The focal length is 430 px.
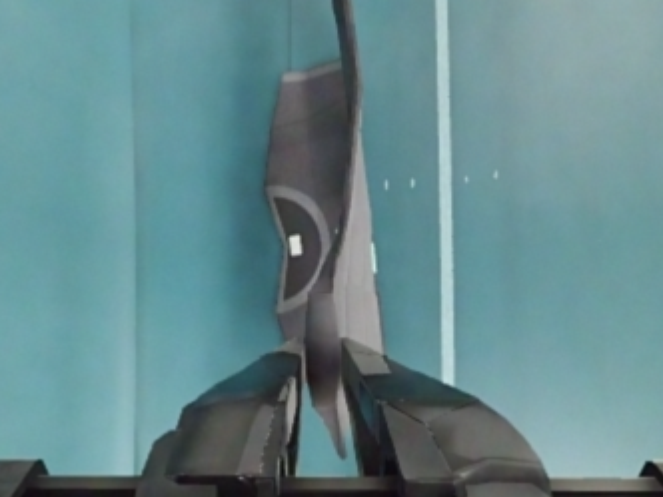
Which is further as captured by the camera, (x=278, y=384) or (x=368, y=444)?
(x=368, y=444)

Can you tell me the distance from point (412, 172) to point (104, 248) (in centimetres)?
40.8

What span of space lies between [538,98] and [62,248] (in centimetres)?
57.1

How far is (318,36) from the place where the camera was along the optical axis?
58.7 cm

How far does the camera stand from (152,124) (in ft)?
2.067

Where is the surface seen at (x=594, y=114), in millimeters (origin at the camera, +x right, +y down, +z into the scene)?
(274, -137, 490)

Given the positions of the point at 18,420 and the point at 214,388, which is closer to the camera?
the point at 214,388

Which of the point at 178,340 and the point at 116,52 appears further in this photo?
the point at 116,52

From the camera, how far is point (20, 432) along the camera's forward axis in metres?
0.417

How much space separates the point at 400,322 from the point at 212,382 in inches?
10.08

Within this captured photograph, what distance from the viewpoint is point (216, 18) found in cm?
63.3

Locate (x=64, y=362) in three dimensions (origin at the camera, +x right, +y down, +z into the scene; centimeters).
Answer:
(-31.9, 13.7, 48.0)

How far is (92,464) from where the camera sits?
0.494 m

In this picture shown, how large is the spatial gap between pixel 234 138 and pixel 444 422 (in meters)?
0.559

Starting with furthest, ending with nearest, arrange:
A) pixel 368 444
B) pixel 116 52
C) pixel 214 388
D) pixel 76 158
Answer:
1. pixel 116 52
2. pixel 76 158
3. pixel 368 444
4. pixel 214 388

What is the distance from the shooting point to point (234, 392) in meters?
0.098

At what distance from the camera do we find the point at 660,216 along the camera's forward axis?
457 mm

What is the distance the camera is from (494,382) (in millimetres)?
463

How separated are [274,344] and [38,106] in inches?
15.36

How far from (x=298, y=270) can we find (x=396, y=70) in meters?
0.269

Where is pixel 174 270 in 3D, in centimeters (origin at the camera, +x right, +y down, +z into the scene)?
(-22.0, 3.3, 58.3)

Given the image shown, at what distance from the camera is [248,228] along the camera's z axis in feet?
1.856

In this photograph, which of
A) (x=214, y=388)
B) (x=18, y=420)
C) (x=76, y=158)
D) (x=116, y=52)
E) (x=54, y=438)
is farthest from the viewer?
(x=116, y=52)
